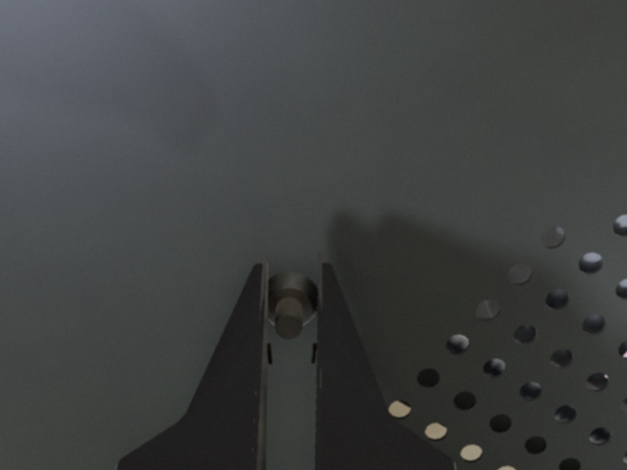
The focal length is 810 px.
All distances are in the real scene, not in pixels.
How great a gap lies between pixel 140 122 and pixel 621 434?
0.316 ft

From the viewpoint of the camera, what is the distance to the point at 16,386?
0.138 metres

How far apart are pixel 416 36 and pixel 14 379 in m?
0.087

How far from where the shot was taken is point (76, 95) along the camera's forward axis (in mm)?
118

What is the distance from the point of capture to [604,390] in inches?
5.39

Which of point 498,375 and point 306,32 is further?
point 498,375

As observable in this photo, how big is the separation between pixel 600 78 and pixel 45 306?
93 mm

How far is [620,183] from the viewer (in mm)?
123

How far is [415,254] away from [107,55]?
55 millimetres

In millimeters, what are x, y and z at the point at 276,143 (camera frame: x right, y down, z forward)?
(-6, -14, 121)

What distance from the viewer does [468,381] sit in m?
0.137

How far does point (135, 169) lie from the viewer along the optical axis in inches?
4.83

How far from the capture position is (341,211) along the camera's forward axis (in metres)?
0.125

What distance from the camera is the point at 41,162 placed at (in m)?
0.122

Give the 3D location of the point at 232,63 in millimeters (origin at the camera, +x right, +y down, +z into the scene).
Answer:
(-12, -25, 116)

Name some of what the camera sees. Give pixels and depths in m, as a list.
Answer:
- dark grey screw [288, 311]: 0.099 m

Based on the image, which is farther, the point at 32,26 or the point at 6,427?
the point at 6,427

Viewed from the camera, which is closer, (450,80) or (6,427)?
(450,80)
